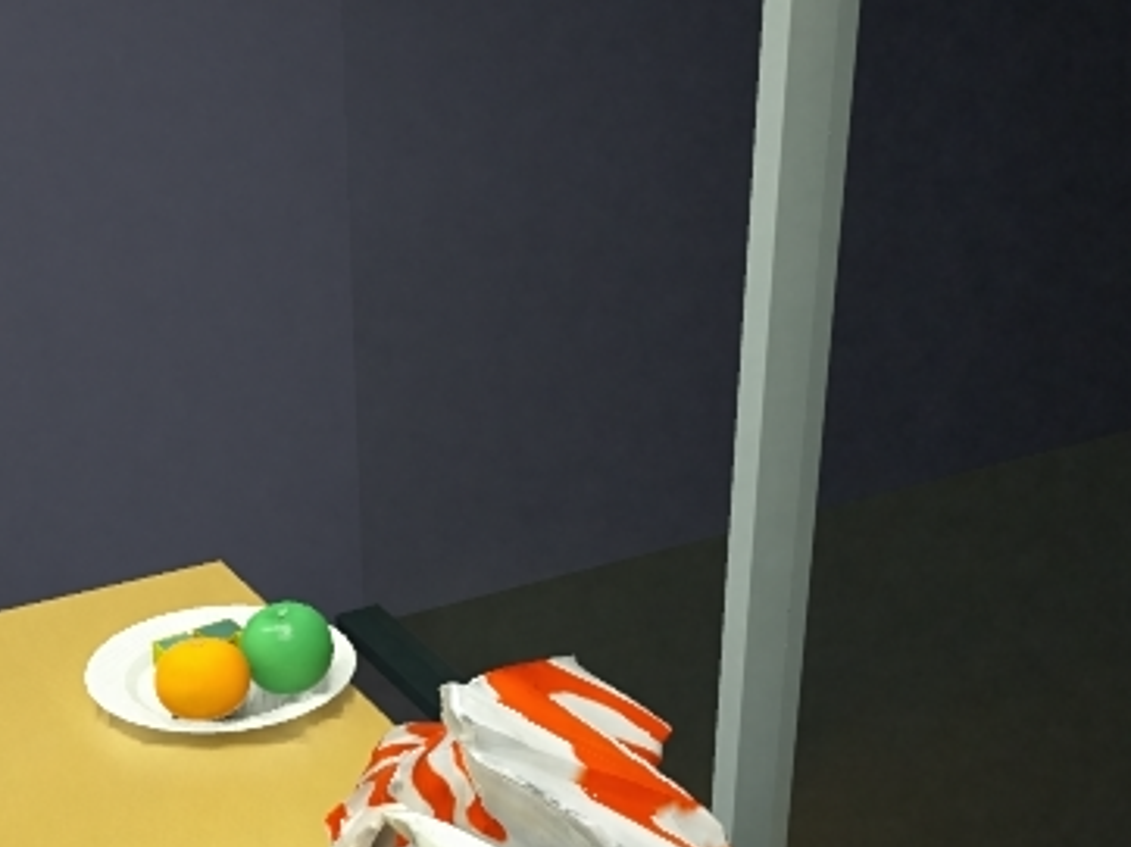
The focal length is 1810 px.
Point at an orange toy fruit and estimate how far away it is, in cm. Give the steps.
Position in the image: (192, 670)
Endpoints: (153, 679), (249, 679)
Size in the image = 249 - 153 = 96 px
Real size ≈ 7.5 cm
Distance from the camera = focal length · real size / size in the image = 1810 · 7.5 / 96 = 141.4 cm
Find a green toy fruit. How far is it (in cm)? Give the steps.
Position in the image: (288, 639)
Endpoints: (287, 603), (287, 696)
Size in the image = 696 - 603 = 93 px
Real size ≈ 7.7 cm
Distance from the camera = focal length · real size / size in the image = 1810 · 7.7 / 93 = 149.9 cm
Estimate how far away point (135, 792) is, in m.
1.377
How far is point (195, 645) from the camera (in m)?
1.451
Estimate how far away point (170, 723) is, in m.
1.440
